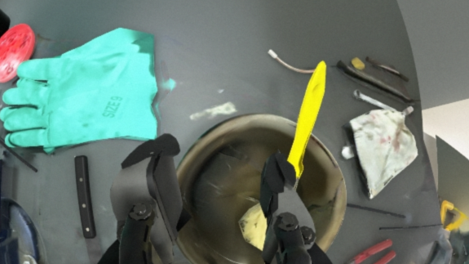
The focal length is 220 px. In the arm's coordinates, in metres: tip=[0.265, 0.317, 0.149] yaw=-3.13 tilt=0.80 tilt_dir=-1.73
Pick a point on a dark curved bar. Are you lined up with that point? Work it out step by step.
Dark curved bar: pixel (405, 100)
Spot straight below the gripper: (205, 165)
Error right in the image ≈ 0.374 m
Error up in the image ≈ 0.122 m
Image right, in the arm's axes = (cos(yaw), sin(yaw)) = (cos(-3.13), sin(-3.13)) = (-1.000, -0.012)
Image up, in the arm's axes = (-sin(yaw), cos(yaw)) = (0.012, -1.000)
Move = error right × image right + error up × image up = 0.374 × (-1.000, -0.012) + 0.122 × (0.012, -1.000) = (-0.373, -0.126) m
New position = tip + move = (0.265, 0.317) + (-0.373, -0.126) = (-0.108, 0.191) m
Length of the move = √((-0.373)² + (-0.126)²) = 0.394 m
Lined up (within 0.02 m)? 0.394 ≥ 0.02, so no
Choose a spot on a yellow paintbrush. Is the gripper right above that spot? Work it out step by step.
Yellow paintbrush: pixel (306, 119)
Spot straight below the gripper: (205, 165)
Error right in the image ≈ 0.090 m
Error up in the image ≈ 0.042 m
Image right, in the arm's axes = (cos(yaw), sin(yaw)) = (cos(-3.13), sin(-3.13)) = (-1.000, -0.012)
Image up, in the arm's axes = (-sin(yaw), cos(yaw)) = (0.012, -1.000)
Move = error right × image right + error up × image up = 0.090 × (-1.000, -0.012) + 0.042 × (0.012, -1.000) = (-0.089, -0.043) m
New position = tip + move = (0.265, 0.317) + (-0.089, -0.043) = (0.176, 0.274) m
Length of the move = √((-0.089)² + (-0.043)²) = 0.099 m
Lined up (within 0.02 m)? 0.099 ≥ 0.02, so no
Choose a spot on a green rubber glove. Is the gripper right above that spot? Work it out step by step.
Green rubber glove: pixel (107, 103)
Spot straight below the gripper: (205, 165)
Error right in the image ≈ -0.123 m
Error up in the image ≈ 0.076 m
Image right, in the arm's axes = (cos(yaw), sin(yaw)) = (cos(-3.13), sin(-3.13)) = (-1.000, -0.012)
Image up, in the arm's axes = (-sin(yaw), cos(yaw)) = (0.012, -1.000)
Move = error right × image right + error up × image up = -0.123 × (-1.000, -0.012) + 0.076 × (0.012, -1.000) = (0.124, -0.075) m
New position = tip + move = (0.265, 0.317) + (0.124, -0.075) = (0.389, 0.242) m
Length of the move = √(0.124² + (-0.075)²) = 0.145 m
Lined up (within 0.02 m)? 0.145 ≥ 0.02, so no
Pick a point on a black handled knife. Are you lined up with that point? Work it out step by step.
Black handled knife: pixel (86, 203)
Spot straight below the gripper: (205, 165)
Error right in the image ≈ -0.148 m
Error up in the image ≈ -0.046 m
Image right, in the arm's axes = (cos(yaw), sin(yaw)) = (cos(-3.13), sin(-3.13)) = (-1.000, -0.012)
Image up, in the arm's axes = (-sin(yaw), cos(yaw)) = (0.012, -1.000)
Move = error right × image right + error up × image up = -0.148 × (-1.000, -0.012) + (-0.046) × (0.012, -1.000) = (0.147, 0.048) m
New position = tip + move = (0.265, 0.317) + (0.147, 0.048) = (0.412, 0.365) m
Length of the move = √(0.147² + 0.048²) = 0.155 m
Lined up (within 0.02 m)? 0.155 ≥ 0.02, so no
